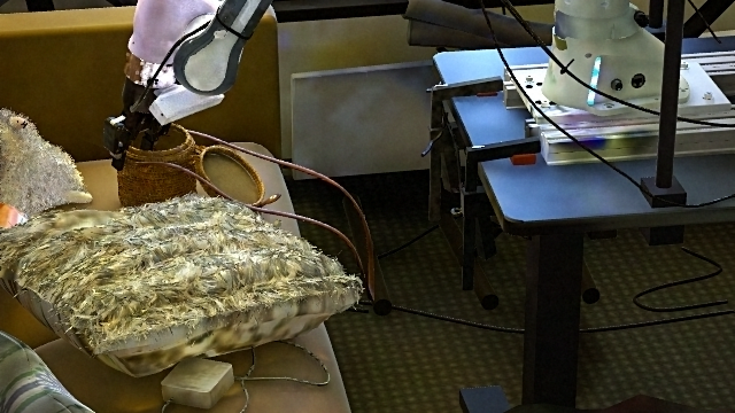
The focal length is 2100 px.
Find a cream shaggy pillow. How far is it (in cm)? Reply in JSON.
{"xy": [103, 263], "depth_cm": 304.4}
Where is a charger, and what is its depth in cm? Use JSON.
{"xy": [206, 383], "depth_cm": 297.5}
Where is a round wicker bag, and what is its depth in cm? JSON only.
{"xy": [175, 169], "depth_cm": 347.7}
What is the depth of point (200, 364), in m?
3.02
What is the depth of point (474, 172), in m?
3.07
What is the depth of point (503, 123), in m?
3.19
